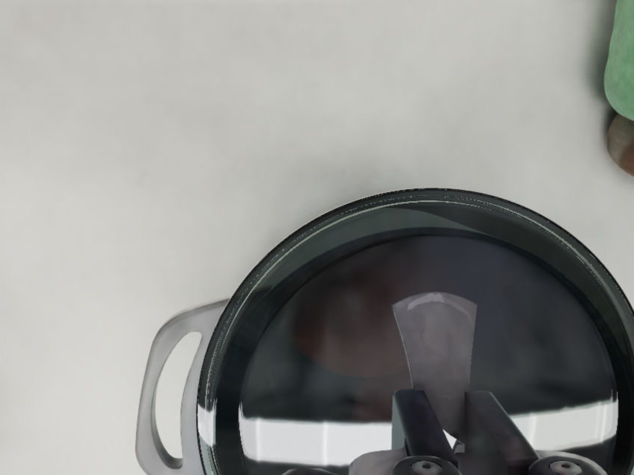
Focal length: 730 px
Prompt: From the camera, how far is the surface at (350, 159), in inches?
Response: Looks like 10.2 in.

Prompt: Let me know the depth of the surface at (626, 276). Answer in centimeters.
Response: Maybe 27.0 cm.

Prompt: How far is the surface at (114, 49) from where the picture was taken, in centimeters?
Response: Depth: 24.9 cm.

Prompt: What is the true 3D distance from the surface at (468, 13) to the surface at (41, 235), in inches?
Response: That's roughly 6.7 in.

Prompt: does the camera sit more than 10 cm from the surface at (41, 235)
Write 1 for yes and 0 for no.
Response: 1

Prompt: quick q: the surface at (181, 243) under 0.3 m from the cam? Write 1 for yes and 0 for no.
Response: 1

